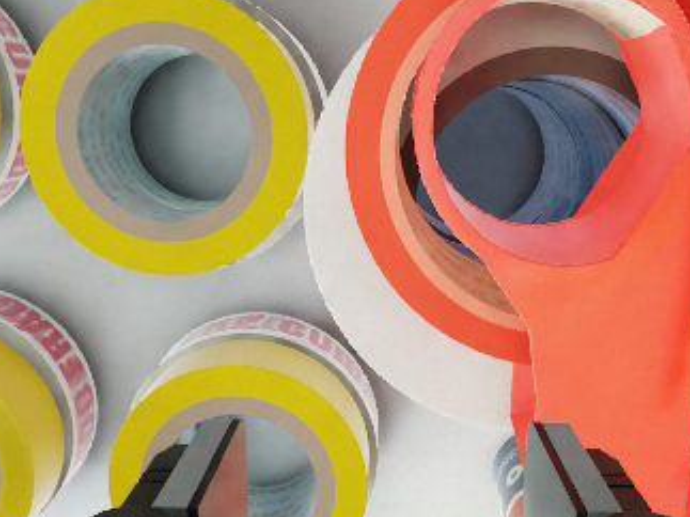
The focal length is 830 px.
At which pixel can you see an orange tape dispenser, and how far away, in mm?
(633, 383), 200 mm

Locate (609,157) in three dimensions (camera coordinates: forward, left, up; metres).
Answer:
(0.314, -0.100, 0.038)

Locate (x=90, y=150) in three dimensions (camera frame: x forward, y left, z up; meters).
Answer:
(0.395, 0.118, 0.050)

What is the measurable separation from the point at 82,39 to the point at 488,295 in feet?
0.79

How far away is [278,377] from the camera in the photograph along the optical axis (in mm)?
397

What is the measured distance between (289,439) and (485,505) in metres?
0.13

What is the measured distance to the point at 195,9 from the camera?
1.203ft

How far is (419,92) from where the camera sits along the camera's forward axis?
192mm

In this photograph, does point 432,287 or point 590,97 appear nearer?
point 432,287

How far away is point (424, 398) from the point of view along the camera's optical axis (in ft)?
0.87

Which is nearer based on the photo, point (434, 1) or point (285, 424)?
point (434, 1)

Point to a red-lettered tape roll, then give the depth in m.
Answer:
(3, 323), 0.445 m

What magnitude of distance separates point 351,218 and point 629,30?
3.70 inches

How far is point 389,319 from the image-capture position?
260mm

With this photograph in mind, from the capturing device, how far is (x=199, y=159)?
465 mm

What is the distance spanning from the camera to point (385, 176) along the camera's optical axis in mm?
199

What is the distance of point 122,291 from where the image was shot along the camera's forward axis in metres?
0.48

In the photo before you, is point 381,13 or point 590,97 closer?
point 590,97

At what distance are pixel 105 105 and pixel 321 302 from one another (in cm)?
15.7
